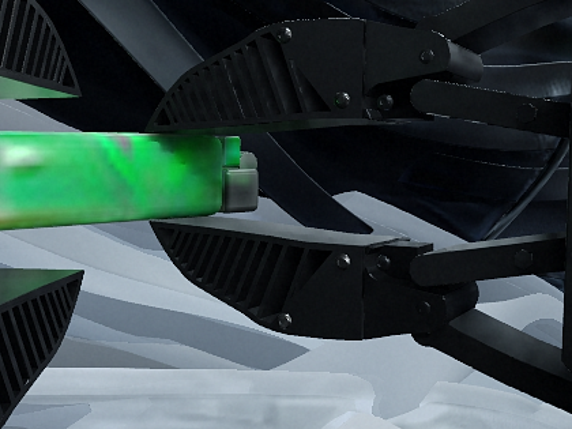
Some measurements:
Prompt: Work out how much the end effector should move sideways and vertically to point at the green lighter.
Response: Right by 14 millimetres; up by 1 millimetre

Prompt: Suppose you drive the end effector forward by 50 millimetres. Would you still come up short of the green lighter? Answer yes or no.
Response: No

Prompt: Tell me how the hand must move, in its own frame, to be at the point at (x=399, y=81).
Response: Right by 80 millimetres; up by 23 millimetres; forward by 18 millimetres

